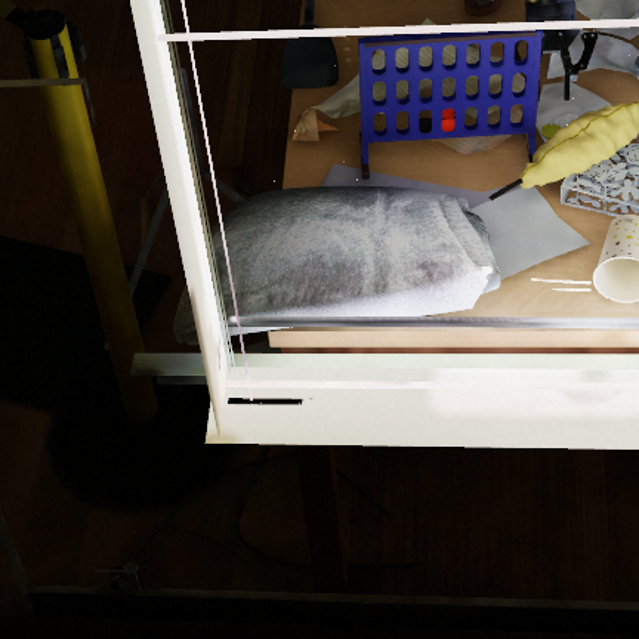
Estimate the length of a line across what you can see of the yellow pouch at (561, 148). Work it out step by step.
Real size: about 6.7 cm
Edge pixels: (554, 134), (575, 172)
Size in the image = sqrt((575 - 554)^2 + (172 - 134)^2) = 43 px
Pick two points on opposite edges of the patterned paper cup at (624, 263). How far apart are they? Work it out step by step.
Real size: about 12.9 cm
Edge pixels: (624, 214), (624, 303)
Size in the image = 303 - 214 = 89 px
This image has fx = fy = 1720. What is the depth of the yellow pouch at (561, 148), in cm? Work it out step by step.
Distance from the camera = focal length * real size / size in the image = 1720 * 6.7 / 43 = 268.0 cm
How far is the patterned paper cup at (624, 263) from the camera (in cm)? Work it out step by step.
Distance from the camera = focal length * real size / size in the image = 1720 * 12.9 / 89 = 249.3 cm
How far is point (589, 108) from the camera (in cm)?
267.4
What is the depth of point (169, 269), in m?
3.611
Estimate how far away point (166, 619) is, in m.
3.054
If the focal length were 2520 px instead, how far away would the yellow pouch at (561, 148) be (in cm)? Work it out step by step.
Distance from the camera = focal length * real size / size in the image = 2520 * 6.7 / 43 = 392.7 cm
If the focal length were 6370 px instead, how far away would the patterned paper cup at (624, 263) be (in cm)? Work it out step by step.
Distance from the camera = focal length * real size / size in the image = 6370 * 12.9 / 89 = 923.3 cm
